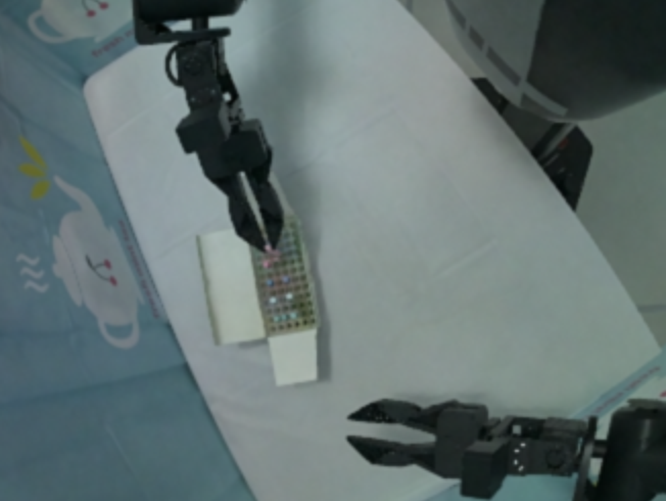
> is the spot at column 227, row 303 nearer to camera compared to the spot at column 186, row 123
True or false?
false
> What depth would a depth sensor at the camera report for the chalk box @ column 295, row 365?
Relative to the camera, the chalk box @ column 295, row 365 sits at a depth of 69.2 cm.
> Camera-to-spot at column 611, row 95 range?
The camera depth at the spot at column 611, row 95 is 34.9 cm.
> Say the depth of the spot at column 552, row 72.
The spot at column 552, row 72 lies at roughly 37.3 cm from the camera.
